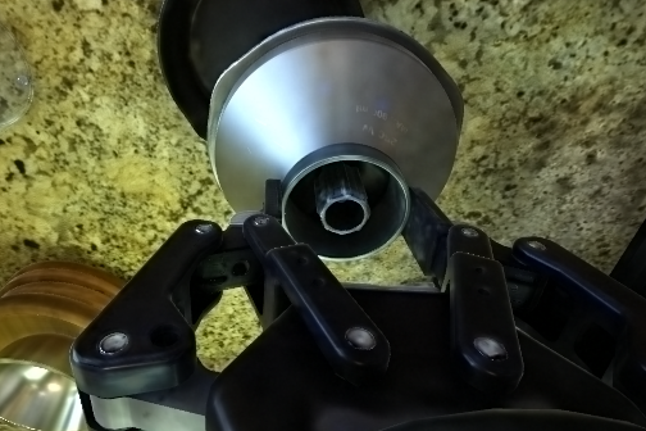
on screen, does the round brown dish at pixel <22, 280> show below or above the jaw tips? below
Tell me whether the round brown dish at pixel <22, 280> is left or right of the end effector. left
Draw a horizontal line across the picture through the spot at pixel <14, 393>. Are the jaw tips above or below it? above
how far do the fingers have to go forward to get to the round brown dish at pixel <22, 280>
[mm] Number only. 175
